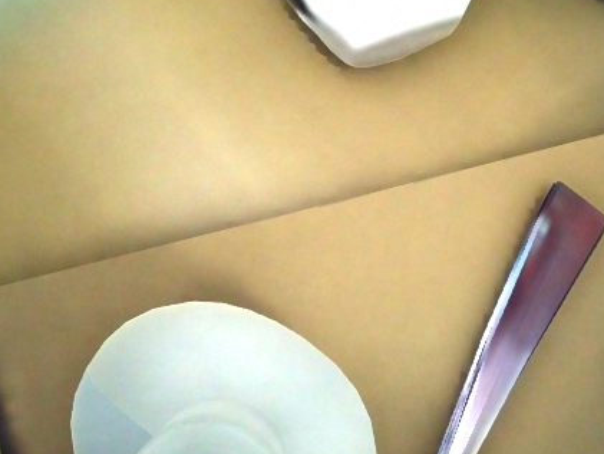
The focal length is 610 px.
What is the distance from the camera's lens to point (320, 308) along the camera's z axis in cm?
13.6

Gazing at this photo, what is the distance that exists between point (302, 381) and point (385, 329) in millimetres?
59

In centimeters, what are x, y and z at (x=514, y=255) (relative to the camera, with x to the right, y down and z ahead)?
(4.9, 0.6, 13.9)

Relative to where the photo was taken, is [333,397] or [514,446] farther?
[514,446]

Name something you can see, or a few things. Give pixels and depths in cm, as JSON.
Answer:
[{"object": "white squeeze bottle", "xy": [279, 410], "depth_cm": 7.4}, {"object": "tweezers", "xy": [501, 352], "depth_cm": 13.0}]

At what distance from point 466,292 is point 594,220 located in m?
0.03

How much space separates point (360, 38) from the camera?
0.452ft

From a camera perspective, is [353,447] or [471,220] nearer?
[353,447]

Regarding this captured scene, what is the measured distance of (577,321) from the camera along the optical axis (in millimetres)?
138

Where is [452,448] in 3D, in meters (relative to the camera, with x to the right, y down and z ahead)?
(0.031, 0.046, 0.126)

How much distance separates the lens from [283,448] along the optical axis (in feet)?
0.23

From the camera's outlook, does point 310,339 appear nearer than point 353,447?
No

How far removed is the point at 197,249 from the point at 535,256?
2.97 inches

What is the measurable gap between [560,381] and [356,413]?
0.234ft

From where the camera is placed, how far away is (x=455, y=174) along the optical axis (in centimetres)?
14.2

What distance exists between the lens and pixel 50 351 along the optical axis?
13.3cm

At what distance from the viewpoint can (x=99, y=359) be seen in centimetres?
8.6

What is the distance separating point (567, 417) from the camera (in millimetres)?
135
